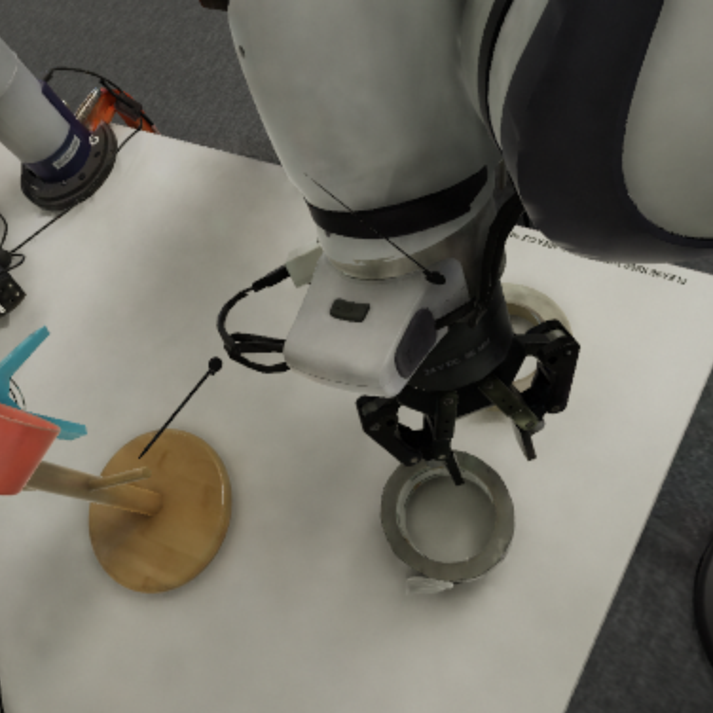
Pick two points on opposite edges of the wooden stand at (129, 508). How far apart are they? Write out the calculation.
Actual size ~ 15.9 cm
Opposite edges: (91, 547), (200, 438)
Size in pixels = sqrt((200 - 91)**2 + (547 - 438)**2) = 154 px
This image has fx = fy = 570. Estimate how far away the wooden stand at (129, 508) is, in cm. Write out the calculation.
Depth = focal length * actual size / size in pixels = 570 * 15.9 / 154 = 58.9 cm
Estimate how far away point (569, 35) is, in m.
0.135
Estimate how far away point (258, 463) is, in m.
0.571
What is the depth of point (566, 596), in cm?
44.1
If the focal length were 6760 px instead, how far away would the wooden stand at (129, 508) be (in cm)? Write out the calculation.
Depth = focal length * actual size / size in pixels = 6760 * 15.9 / 154 = 697.9 cm
